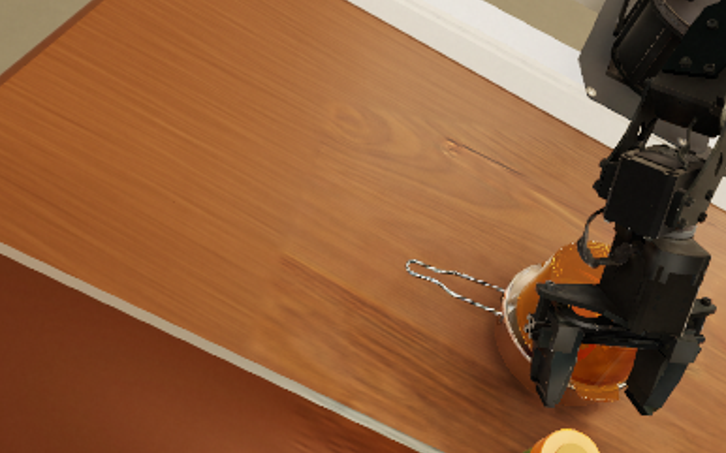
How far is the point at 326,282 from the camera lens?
0.640 m

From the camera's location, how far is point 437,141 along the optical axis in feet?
2.479

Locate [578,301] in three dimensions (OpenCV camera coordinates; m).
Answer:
(0.106, 0.037, 0.511)

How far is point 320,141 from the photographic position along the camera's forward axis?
0.717 metres

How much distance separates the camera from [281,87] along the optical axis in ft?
2.424

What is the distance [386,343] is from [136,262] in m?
0.156

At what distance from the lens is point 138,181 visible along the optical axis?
2.109ft

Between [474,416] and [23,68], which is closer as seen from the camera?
[474,416]

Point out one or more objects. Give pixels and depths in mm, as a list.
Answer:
- silver pot (521, 359): 623 mm

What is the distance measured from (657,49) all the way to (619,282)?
360 millimetres

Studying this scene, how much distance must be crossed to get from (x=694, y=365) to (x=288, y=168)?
11.94 inches

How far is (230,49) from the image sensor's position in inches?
29.40

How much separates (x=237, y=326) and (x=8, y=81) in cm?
22.2

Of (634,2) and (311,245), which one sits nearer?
(311,245)

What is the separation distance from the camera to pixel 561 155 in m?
0.792

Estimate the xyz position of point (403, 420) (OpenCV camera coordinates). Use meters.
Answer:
(0.023, 0.111, 0.594)

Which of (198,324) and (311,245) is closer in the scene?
(198,324)

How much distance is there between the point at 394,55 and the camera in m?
0.803
